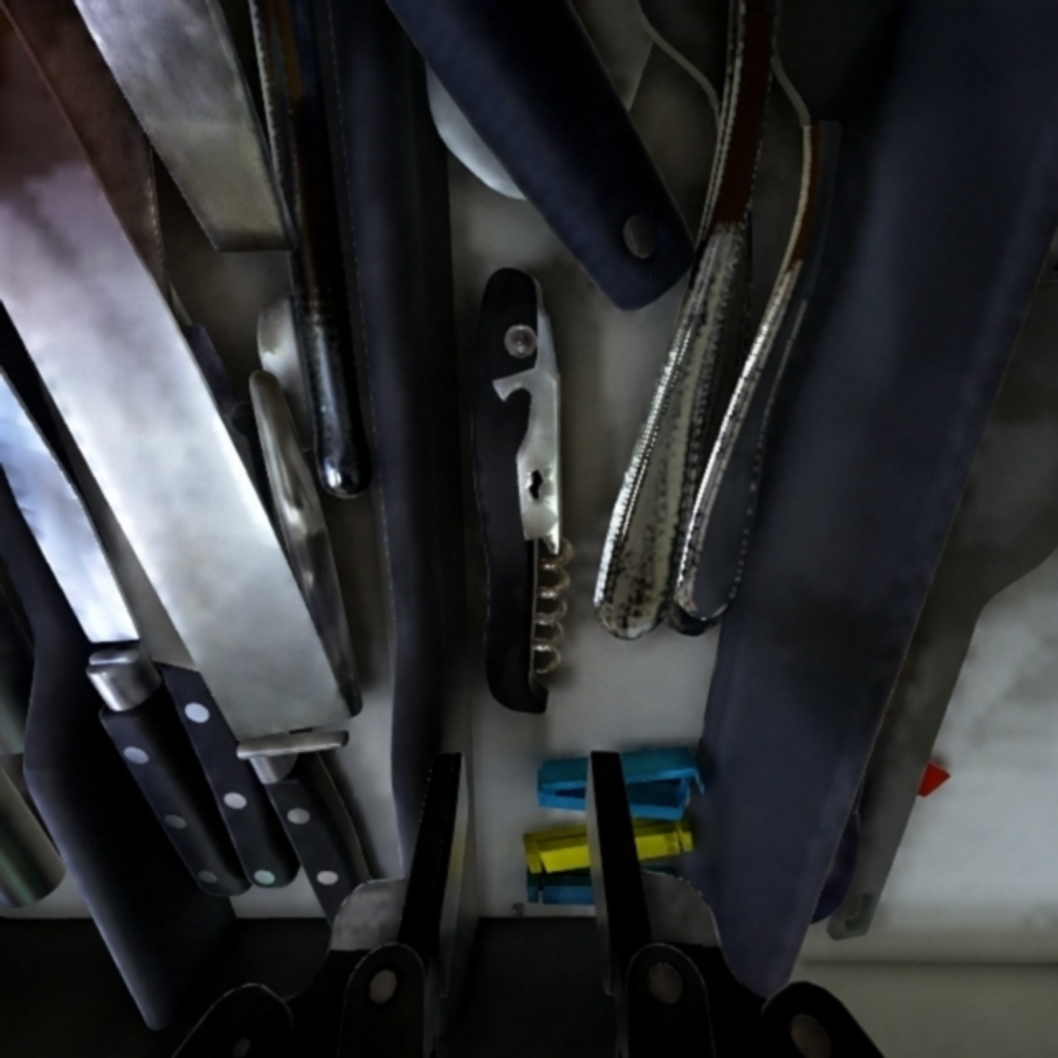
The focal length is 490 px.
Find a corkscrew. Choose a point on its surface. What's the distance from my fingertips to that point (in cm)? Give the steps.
Where the fingertips would meet: pixel (527, 776), depth ≈ 12.0 cm
Corkscrew: pixel (523, 485), depth ≈ 12.9 cm
Ahead = object depth - fingertip depth = 12.9 - 12.0 = 0.9 cm
Right of the fingertips ≈ -0.1 cm
Down from the fingertips ≈ -7.2 cm
Distance = sqrt(ahead^2 + right^2 + down^2) = sqrt(0.9^2 + (-0.1)^2 + (-7.2)^2) = 7.3 cm
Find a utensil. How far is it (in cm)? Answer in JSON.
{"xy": [210, 151], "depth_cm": 9.4}
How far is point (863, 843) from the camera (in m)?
0.193
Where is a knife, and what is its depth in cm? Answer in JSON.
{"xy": [169, 767], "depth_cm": 15.9}
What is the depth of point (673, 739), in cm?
18.2
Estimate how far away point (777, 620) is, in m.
0.139
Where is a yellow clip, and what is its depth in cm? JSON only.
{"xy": [567, 842], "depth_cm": 19.2}
